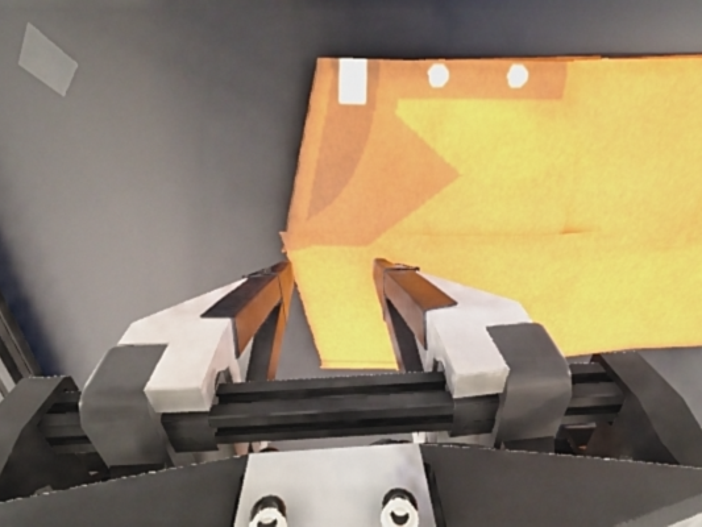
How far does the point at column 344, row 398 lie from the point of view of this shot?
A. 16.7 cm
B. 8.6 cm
B. 8.6 cm
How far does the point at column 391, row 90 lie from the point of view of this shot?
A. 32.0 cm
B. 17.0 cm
B. 17.0 cm
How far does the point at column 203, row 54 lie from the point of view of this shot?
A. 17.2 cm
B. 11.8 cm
A. 17.2 cm
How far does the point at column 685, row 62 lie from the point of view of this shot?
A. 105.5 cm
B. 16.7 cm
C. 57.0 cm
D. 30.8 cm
B. 16.7 cm
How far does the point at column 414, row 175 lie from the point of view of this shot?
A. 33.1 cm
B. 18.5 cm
B. 18.5 cm
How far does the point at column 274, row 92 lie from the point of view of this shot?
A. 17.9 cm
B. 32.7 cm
A. 17.9 cm
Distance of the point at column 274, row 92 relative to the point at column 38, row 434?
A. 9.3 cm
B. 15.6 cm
B. 15.6 cm
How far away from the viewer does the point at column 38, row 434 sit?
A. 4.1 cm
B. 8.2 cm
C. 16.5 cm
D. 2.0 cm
B. 8.2 cm
